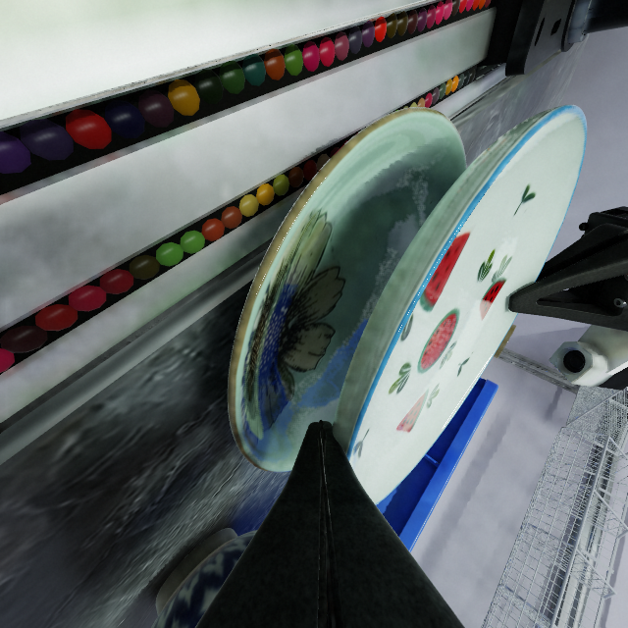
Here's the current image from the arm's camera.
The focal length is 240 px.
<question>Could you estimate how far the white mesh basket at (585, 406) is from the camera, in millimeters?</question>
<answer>Roughly 569mm from the viewpoint.</answer>
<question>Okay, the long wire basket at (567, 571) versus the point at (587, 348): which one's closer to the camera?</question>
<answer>It looks like the point at (587, 348) is nearer.</answer>
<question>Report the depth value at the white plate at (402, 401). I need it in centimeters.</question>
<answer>Around 14.0cm.</answer>
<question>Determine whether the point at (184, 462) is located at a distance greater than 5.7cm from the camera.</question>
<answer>Yes.</answer>
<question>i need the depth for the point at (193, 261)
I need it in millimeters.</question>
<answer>Roughly 79mm from the viewpoint.</answer>
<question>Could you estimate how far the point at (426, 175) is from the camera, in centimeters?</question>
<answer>Around 12.7cm.</answer>
